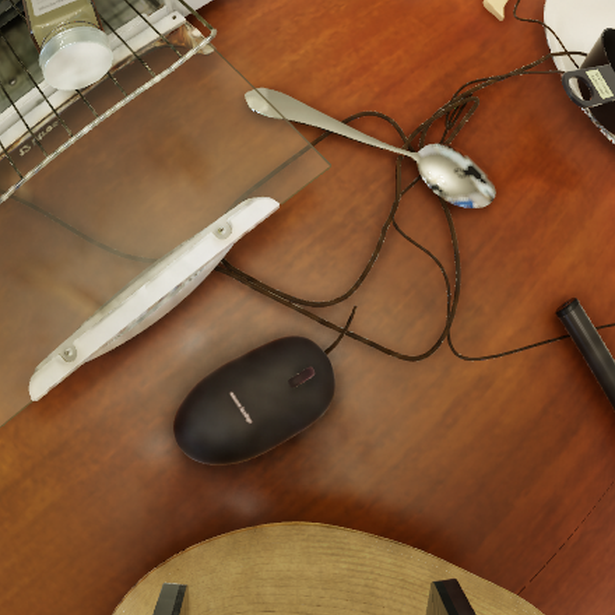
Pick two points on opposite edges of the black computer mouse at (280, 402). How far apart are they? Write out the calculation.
Actual size ≈ 5.8 cm
Edges: (254, 349), (296, 434)
Size in the image = √((296 − 254)² + (434 − 349)²) = 95 px
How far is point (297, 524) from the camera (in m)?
0.248
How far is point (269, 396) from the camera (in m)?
0.278
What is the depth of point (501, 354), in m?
0.318
